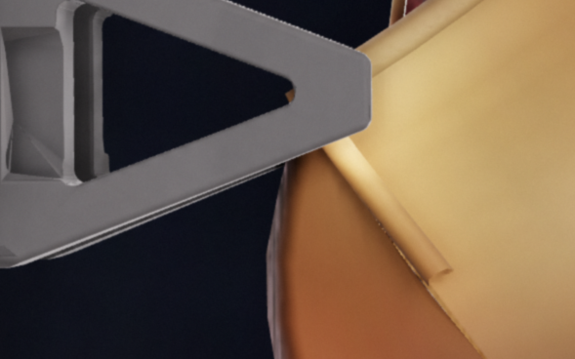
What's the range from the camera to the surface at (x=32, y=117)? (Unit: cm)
52.2 centimeters.
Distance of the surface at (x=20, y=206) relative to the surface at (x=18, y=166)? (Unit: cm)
1.0 centimeters.
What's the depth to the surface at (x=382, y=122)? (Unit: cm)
53.3 centimeters.
